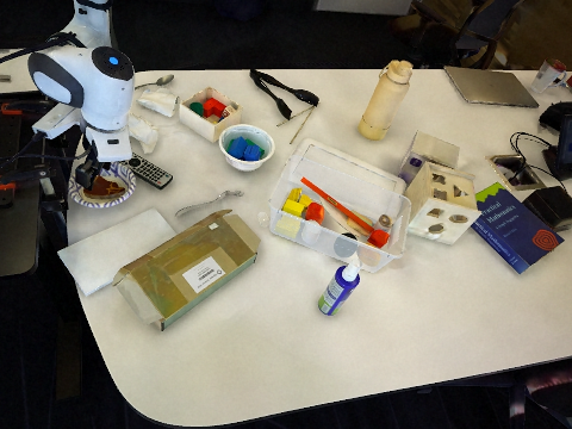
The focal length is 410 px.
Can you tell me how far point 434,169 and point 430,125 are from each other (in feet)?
1.396

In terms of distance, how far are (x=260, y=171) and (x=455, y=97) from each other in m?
0.941

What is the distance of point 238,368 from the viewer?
80.2 cm

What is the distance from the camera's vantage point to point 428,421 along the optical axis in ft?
5.152

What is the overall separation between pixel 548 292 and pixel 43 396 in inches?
62.14

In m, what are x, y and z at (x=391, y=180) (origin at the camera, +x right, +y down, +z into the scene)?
(0.313, -0.101, 1.222)

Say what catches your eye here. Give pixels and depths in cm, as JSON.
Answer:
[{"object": "brown cardboard package", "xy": [181, 279], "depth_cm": 83.3}, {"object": "crumpled paper towel", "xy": [143, 132], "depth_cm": 110.1}, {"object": "blue book", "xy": [515, 238], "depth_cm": 113.1}, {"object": "wooden shape sorter", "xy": [427, 207], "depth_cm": 103.5}]

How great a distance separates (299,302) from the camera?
921 mm

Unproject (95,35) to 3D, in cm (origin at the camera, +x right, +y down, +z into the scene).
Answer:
(-35.1, -33.1, 74.4)

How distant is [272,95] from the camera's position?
1.339 metres

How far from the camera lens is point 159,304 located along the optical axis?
792 mm

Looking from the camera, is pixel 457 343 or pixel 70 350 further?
pixel 70 350

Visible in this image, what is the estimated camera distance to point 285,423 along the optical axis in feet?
4.774

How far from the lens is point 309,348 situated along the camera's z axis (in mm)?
859

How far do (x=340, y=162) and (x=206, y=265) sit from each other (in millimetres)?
556

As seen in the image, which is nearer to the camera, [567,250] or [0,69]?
[0,69]

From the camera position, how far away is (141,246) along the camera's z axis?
2.989 feet

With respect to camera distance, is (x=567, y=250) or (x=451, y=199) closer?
(x=451, y=199)
